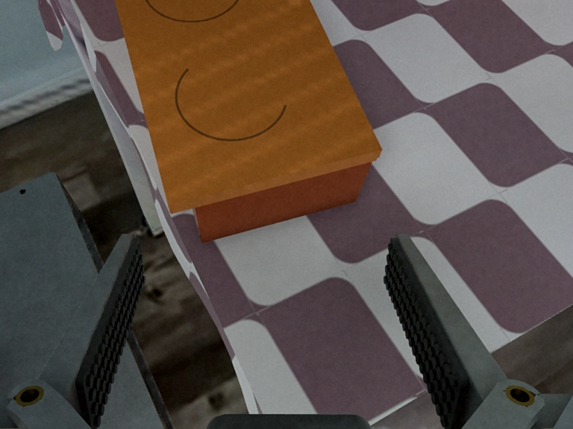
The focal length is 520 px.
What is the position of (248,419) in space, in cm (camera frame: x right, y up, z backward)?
(-0.5, -2.9, -7.2)

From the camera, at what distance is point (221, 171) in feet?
1.020

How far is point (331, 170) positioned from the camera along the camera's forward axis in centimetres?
32.7

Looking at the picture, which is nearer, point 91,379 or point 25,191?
point 91,379

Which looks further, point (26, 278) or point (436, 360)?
point (26, 278)

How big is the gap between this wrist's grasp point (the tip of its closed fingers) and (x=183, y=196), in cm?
10.6

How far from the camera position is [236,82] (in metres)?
0.341

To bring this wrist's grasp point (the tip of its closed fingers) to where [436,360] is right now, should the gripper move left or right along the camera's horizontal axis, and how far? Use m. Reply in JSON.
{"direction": "right", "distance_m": 0.050}

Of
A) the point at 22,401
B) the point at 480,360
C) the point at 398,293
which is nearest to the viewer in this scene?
the point at 22,401

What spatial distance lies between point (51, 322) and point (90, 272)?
91 millimetres

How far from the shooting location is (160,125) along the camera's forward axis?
1.058ft

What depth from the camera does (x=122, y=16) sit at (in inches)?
14.19

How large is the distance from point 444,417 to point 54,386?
100mm

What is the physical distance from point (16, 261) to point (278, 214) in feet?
1.988

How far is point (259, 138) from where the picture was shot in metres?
0.323

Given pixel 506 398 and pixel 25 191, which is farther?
pixel 25 191

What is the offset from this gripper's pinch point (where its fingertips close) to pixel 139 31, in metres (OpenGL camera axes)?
(-0.093, 0.138, -0.144)

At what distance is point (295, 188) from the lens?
1.101ft

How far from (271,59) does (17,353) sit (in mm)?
621

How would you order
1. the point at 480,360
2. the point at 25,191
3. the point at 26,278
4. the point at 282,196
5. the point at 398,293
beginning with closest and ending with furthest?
the point at 480,360, the point at 398,293, the point at 282,196, the point at 26,278, the point at 25,191

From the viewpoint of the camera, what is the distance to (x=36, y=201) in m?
0.840

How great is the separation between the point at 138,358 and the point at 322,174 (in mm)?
665

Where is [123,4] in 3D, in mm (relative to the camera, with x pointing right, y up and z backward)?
(-117, 151, -366)

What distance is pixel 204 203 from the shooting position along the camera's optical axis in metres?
0.312

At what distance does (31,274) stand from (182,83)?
1.915 ft

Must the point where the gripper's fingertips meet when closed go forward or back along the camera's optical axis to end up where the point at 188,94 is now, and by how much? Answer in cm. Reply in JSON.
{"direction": "forward", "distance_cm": 12.4}

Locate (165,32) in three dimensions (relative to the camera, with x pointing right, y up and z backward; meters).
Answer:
(-0.084, 0.127, -0.356)
